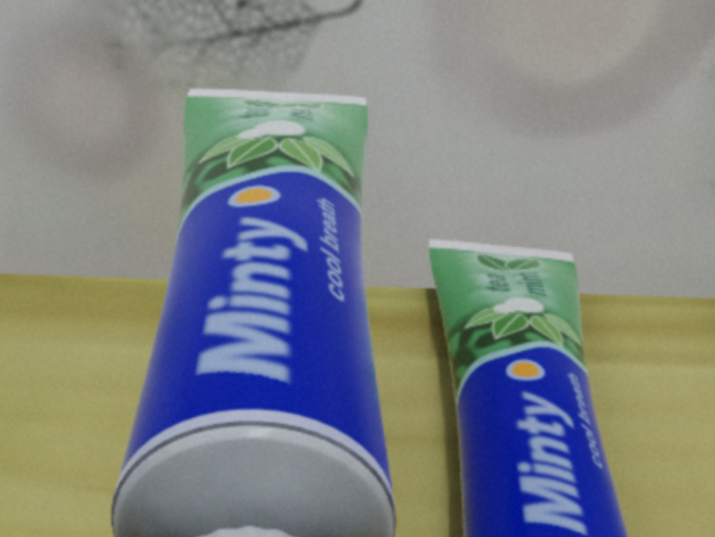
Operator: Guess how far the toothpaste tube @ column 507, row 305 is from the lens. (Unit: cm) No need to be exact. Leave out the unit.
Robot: 22
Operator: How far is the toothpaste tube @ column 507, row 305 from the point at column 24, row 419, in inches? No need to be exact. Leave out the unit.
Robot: 5
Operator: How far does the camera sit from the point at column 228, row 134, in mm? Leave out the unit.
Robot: 163
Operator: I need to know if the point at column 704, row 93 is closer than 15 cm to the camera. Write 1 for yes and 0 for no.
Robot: 0
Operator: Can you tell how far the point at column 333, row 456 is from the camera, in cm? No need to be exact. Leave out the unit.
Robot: 8
